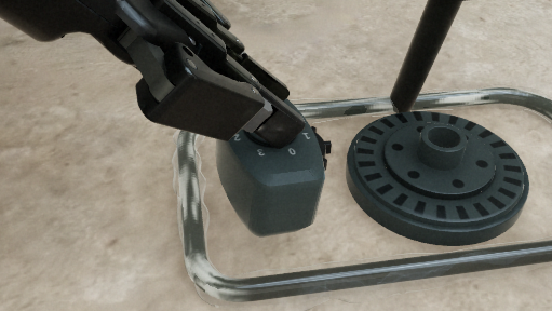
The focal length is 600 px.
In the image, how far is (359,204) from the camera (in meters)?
0.39

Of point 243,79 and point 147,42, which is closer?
point 147,42

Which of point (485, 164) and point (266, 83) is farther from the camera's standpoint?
point (485, 164)

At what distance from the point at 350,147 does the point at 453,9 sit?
0.12 metres

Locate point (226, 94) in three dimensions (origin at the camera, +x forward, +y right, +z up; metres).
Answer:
(0.252, -0.021, 0.026)

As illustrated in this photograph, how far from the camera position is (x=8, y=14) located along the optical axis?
240 mm

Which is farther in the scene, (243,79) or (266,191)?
(266,191)

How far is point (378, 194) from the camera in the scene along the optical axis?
37.4 cm

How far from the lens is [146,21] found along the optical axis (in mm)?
244

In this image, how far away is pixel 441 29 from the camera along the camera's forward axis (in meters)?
0.37

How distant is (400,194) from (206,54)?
0.16m

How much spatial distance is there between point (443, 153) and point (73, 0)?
0.24m

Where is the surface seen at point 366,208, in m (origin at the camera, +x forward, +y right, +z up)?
(0.381, 0.058, -0.034)

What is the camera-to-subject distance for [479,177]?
1.248 ft

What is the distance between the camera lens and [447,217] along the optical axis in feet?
1.18

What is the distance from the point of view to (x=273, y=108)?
0.32 metres

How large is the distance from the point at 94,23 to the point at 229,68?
67mm
